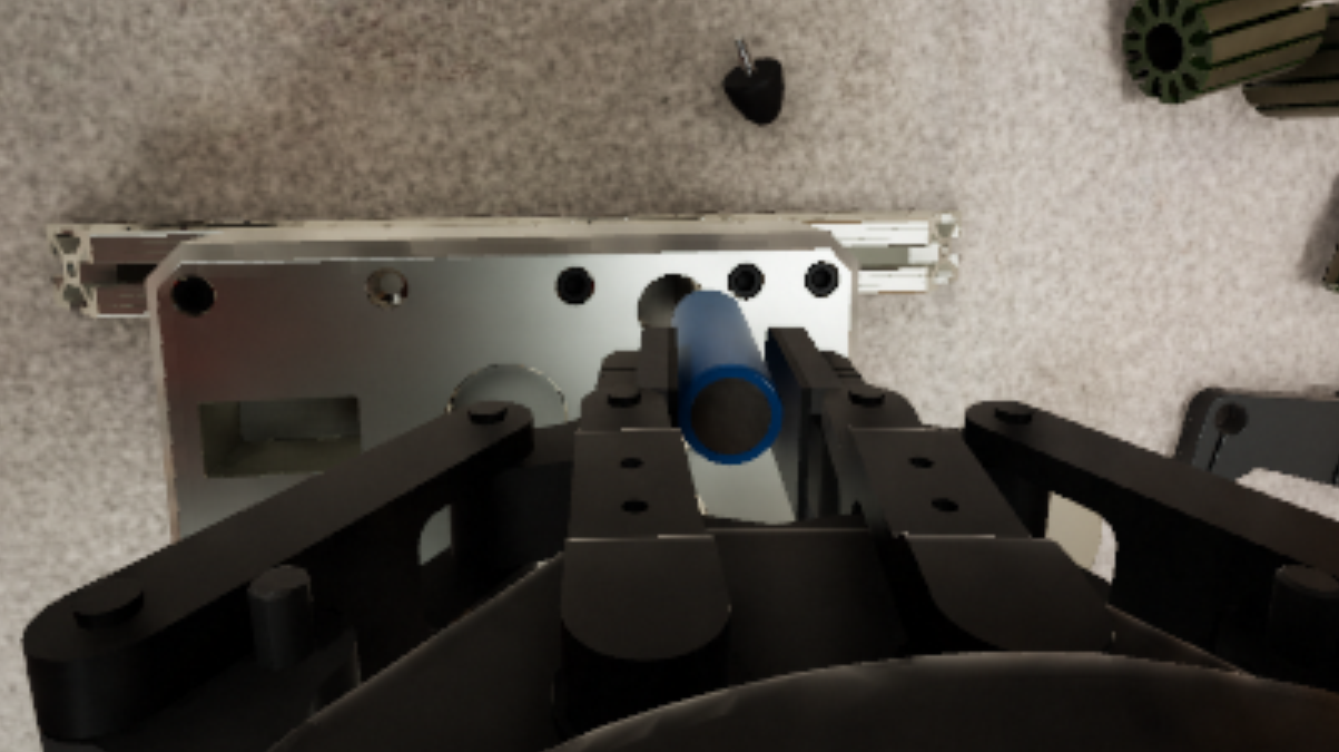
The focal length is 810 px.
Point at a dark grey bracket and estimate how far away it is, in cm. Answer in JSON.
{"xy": [1323, 436], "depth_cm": 30.8}
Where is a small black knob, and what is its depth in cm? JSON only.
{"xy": [759, 85], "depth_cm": 25.3}
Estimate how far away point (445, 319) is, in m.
0.207
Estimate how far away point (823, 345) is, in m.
0.222
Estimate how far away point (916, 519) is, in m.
0.073
